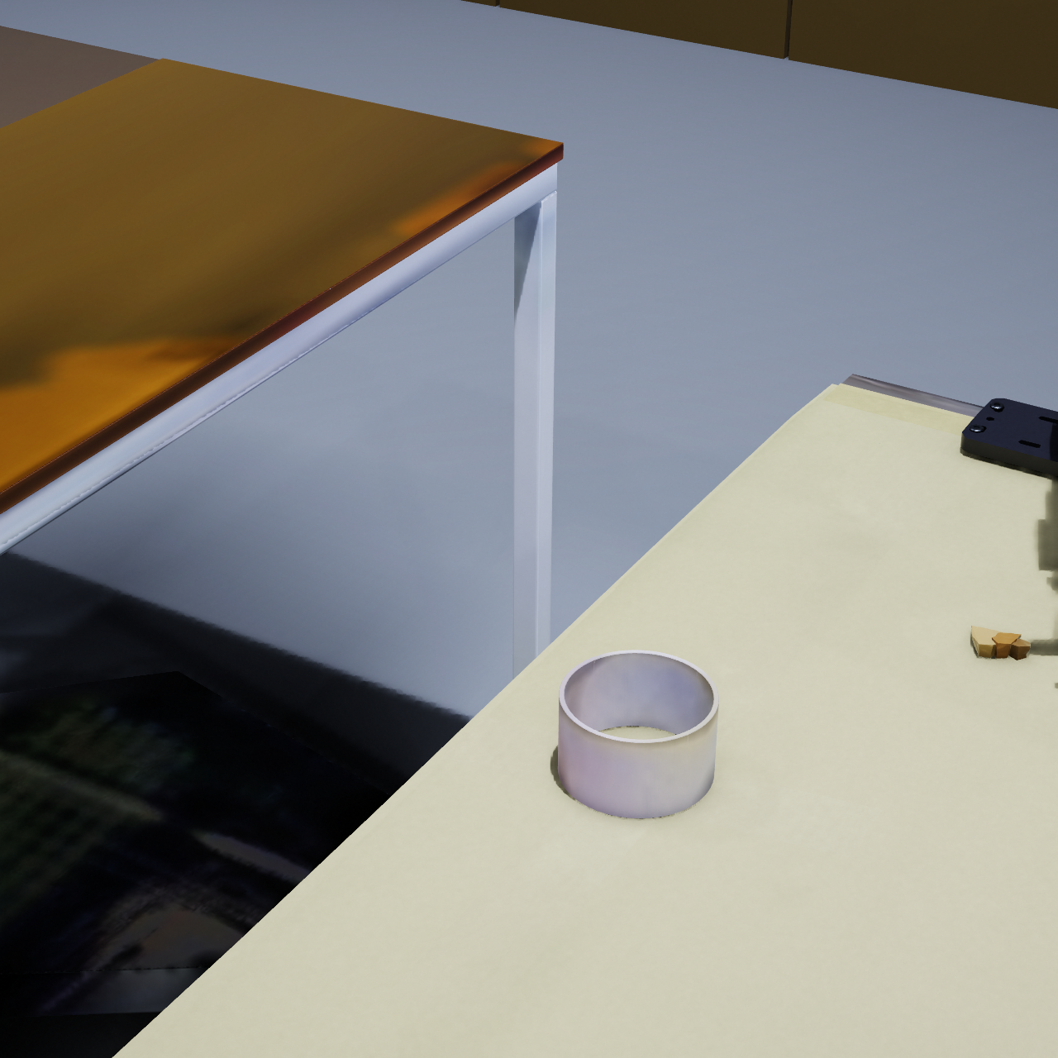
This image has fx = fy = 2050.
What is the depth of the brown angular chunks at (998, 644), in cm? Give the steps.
Real span: about 3.1 cm
Endpoints: (972, 640), (1029, 649)
Apparent span = sqrt((1029 - 972)^2 + (649 - 640)^2) = 58 px
Depth = focal length * real span / apparent span = 2050 * 3.1 / 58 = 109.6 cm
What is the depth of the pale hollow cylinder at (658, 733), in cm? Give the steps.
Real span: about 8.1 cm
Endpoints: (558, 732), (716, 735)
Apparent span = sqrt((716 - 558)^2 + (735 - 732)^2) = 158 px
Depth = focal length * real span / apparent span = 2050 * 8.1 / 158 = 105.1 cm
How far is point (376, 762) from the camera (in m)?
2.48
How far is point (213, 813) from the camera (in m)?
2.30
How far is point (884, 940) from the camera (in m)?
0.96
